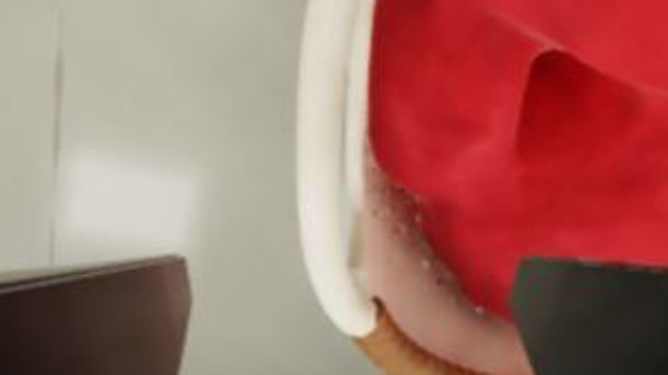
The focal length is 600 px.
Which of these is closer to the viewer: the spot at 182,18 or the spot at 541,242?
The spot at 541,242.
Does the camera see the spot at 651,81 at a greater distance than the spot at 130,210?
No.
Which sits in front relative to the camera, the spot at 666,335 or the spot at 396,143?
The spot at 666,335.
